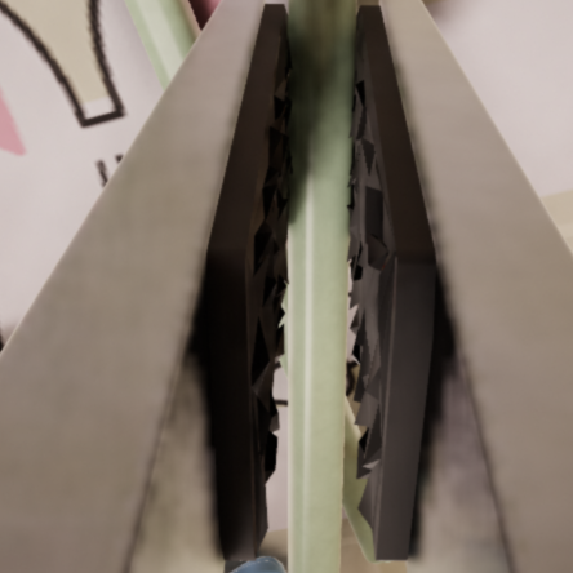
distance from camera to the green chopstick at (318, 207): 8.7 cm
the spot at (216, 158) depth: 5.1 cm
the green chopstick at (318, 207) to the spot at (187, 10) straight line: 3.4 cm
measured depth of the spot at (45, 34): 11.3 cm
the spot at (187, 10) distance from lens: 10.5 cm
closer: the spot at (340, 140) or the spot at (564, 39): The spot at (340, 140)
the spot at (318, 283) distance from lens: 9.2 cm
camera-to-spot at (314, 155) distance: 8.4 cm
